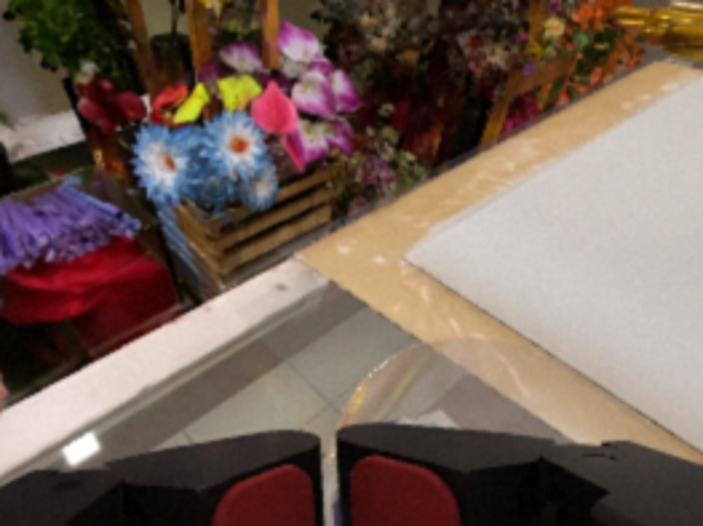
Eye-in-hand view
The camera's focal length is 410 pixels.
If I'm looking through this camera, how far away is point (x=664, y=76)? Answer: 708 mm.
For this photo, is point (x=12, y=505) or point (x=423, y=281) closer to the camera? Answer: Point (x=12, y=505).
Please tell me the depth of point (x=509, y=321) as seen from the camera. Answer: 290 mm.
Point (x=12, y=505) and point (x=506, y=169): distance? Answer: 469 mm.
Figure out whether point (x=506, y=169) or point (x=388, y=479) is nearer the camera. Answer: Point (x=388, y=479).
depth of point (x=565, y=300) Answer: 312 mm.
